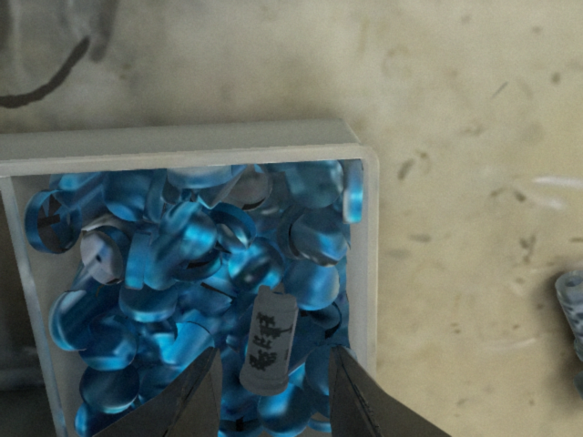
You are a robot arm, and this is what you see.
Distance of the shiny blue disc at (243,230) from the lens?
A. 15.6 cm
B. 63.7 cm
C. 31.5 cm
-> A
So is the spot at pixel (372,387) further from the camera than 20 cm, would you say?
A. No
B. Yes
-> A
Say the depth of the spot at pixel (117,367).
A. 32.0 cm
B. 15.9 cm
C. 3.9 cm
D. 7.9 cm
-> B
does the spot at pixel (86,315) sit further than 40 cm away from the lens
A. Yes
B. No
-> B
